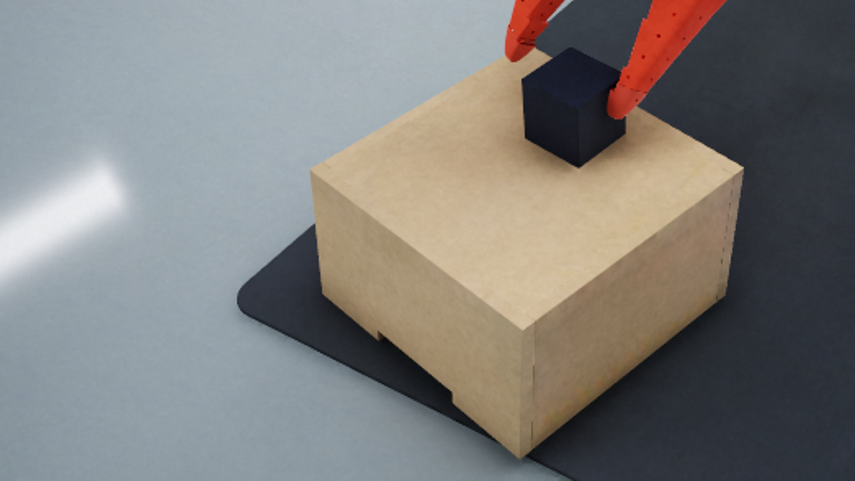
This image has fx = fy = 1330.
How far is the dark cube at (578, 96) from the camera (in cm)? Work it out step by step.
Real size ≈ 4.1 cm
Endpoints: (551, 151), (597, 59)
Size in pixels = sqrt((597 - 551)^2 + (151 - 59)^2) = 103 px
Distance from the camera = focal length * real size / size in pixels = 1330 * 4.1 / 103 = 52.9 cm
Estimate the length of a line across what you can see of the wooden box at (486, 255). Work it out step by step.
Real size ≈ 13.9 cm
Endpoints: (386, 336), (658, 119)
Size in pixels = sqrt((658 - 386)^2 + (336 - 119)^2) = 348 px
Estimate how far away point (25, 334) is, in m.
0.562
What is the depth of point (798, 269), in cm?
56.7
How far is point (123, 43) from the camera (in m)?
0.726
